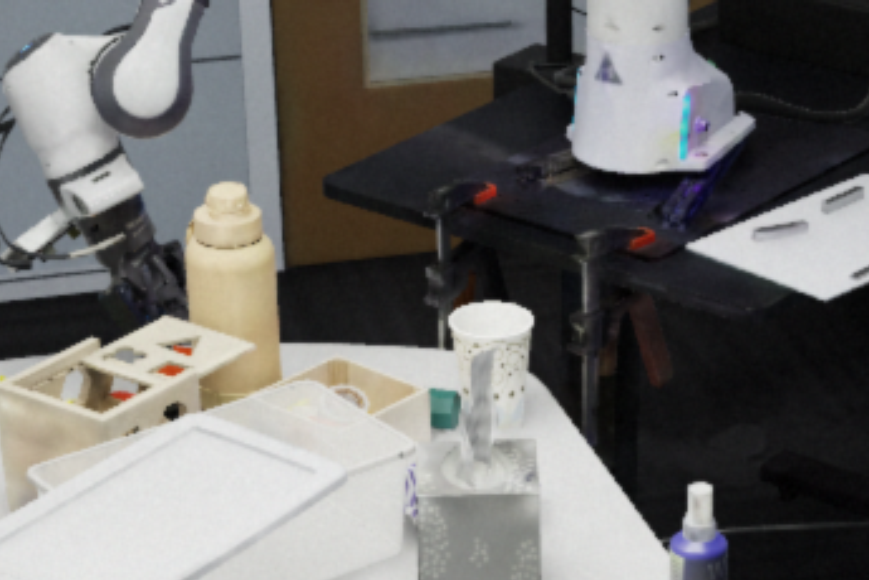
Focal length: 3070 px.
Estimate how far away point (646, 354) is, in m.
3.326
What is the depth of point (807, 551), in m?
4.420
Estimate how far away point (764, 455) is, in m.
4.691
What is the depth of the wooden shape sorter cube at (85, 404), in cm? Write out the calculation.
Real size ~ 25.6 cm
Opposite edges: (0, 450), (220, 332)
Apparent size = sqrt((220 - 0)**2 + (450 - 332)**2) = 250 px
Depth = focal length * real size / apparent size = 3070 * 25.6 / 250 = 314.4 cm
